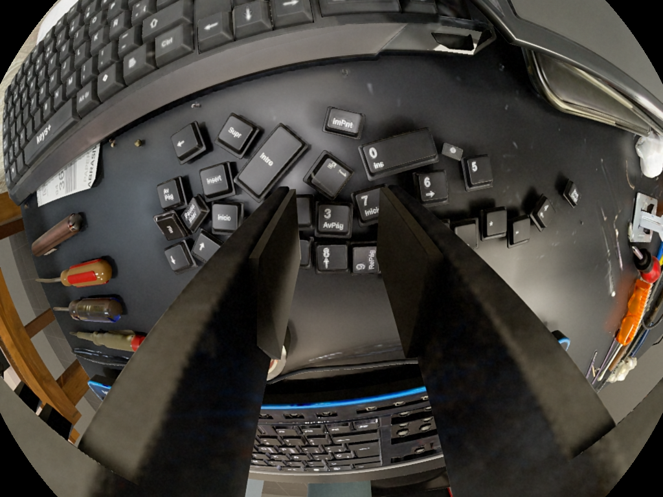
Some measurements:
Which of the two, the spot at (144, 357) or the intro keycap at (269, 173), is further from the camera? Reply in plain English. Between the spot at (144, 357) and the intro keycap at (269, 173), the more distant from the lens is the intro keycap at (269, 173).
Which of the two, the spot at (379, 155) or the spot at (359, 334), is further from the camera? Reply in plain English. Between the spot at (379, 155) and the spot at (359, 334), the more distant from the lens is the spot at (359, 334).
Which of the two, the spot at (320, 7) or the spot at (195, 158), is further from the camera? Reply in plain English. Between the spot at (320, 7) and the spot at (195, 158), the more distant from the lens is the spot at (195, 158).
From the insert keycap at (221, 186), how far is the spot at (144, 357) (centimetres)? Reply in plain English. The actual distance between the insert keycap at (221, 186) and the spot at (144, 357) is close to 10.6 centimetres.
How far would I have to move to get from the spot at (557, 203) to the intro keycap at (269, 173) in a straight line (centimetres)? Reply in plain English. The estimated distance from the intro keycap at (269, 173) to the spot at (557, 203) is 17.8 centimetres.
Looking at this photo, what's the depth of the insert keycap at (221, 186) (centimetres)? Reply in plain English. The estimated depth of the insert keycap at (221, 186) from the camera is 11.3 centimetres.
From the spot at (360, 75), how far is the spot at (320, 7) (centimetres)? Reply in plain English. The estimated distance from the spot at (320, 7) to the spot at (360, 75) is 4.1 centimetres.
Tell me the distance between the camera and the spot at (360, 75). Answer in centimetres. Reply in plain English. The camera depth at the spot at (360, 75) is 10.4 centimetres.
